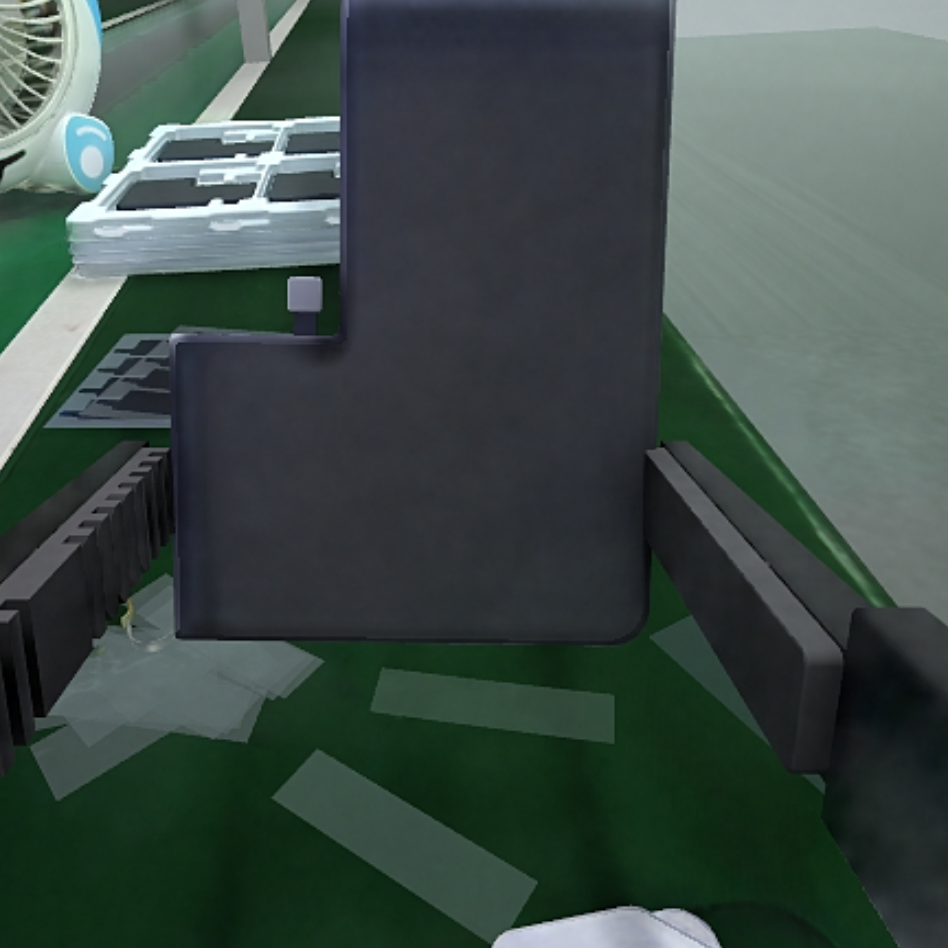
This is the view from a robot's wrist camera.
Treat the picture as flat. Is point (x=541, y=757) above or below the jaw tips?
below
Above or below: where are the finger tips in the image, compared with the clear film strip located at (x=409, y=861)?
above
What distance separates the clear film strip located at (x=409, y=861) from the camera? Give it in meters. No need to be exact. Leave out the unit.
0.19
